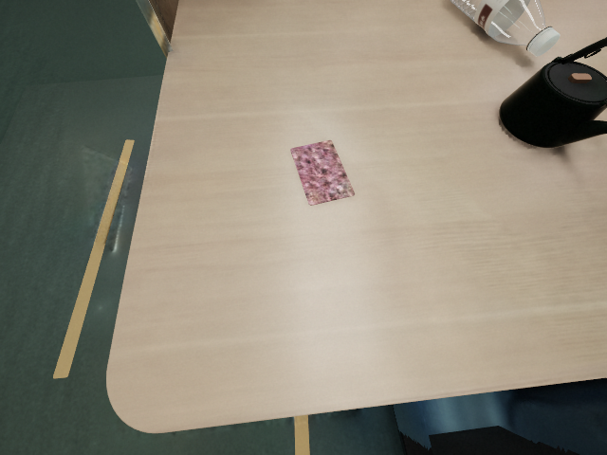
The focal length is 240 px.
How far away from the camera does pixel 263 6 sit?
429 millimetres

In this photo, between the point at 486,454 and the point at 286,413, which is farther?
the point at 486,454

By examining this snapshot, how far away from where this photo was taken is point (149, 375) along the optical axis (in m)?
0.204

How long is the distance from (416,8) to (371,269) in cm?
49.8

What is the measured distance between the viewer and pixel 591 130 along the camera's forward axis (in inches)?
10.56

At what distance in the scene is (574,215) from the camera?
0.893 ft

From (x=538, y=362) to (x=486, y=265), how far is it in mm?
90

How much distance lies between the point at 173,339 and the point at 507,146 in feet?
1.452

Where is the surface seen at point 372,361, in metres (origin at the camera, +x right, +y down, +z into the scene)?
(0.060, 0.118, 0.211)

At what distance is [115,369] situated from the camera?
206 millimetres

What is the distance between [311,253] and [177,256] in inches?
5.38

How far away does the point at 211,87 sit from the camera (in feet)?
1.131

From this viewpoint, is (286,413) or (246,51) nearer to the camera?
(286,413)

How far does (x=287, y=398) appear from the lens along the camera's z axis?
0.200 metres

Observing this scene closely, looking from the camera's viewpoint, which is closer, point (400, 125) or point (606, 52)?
point (400, 125)

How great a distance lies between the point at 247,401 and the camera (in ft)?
0.651

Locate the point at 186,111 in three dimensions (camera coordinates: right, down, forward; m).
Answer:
(-0.158, -0.157, 0.326)
